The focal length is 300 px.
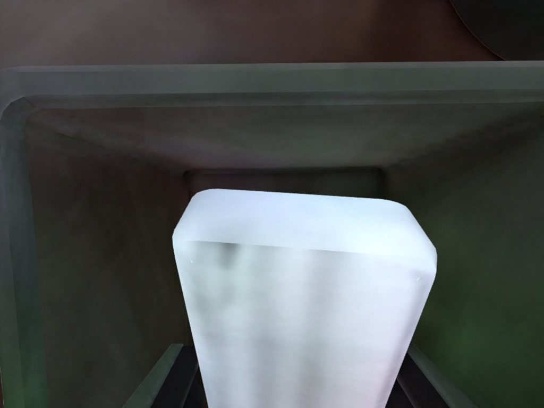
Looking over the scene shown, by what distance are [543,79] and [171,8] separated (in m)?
0.191

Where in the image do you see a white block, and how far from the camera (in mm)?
(290, 334), 83 mm

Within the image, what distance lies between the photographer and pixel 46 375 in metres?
0.085

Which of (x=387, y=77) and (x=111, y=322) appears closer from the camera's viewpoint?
(x=387, y=77)

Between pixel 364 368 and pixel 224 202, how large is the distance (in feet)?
0.206

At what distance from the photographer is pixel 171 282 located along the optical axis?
6.47 inches

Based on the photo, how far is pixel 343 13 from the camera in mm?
184

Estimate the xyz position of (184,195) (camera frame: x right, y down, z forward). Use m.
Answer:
(-0.052, -0.005, 0.180)

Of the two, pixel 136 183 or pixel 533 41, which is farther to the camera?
pixel 533 41

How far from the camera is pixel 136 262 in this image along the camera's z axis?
0.131 metres

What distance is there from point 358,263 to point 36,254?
8.4 cm

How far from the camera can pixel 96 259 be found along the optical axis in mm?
105

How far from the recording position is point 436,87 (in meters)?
0.072

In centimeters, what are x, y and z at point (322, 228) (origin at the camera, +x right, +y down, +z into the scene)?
(1.2, 0.6, 7.3)

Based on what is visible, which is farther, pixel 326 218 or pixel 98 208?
pixel 98 208

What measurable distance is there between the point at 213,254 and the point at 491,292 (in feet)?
0.326

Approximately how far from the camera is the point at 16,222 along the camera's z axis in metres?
0.076

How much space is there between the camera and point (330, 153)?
5.46 inches
